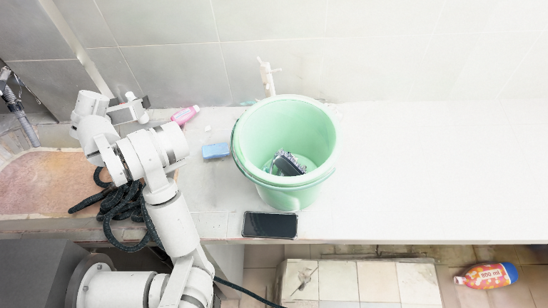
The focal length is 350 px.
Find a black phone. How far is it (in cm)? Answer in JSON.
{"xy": [262, 224], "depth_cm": 114.6}
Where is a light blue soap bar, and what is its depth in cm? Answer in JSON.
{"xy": [215, 150], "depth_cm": 128.4}
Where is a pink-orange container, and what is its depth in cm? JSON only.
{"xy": [491, 280], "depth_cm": 187.2}
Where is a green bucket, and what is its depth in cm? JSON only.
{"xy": [310, 139], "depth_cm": 118.8}
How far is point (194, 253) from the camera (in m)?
0.75
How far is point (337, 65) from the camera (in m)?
1.25
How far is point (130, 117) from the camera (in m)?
1.00
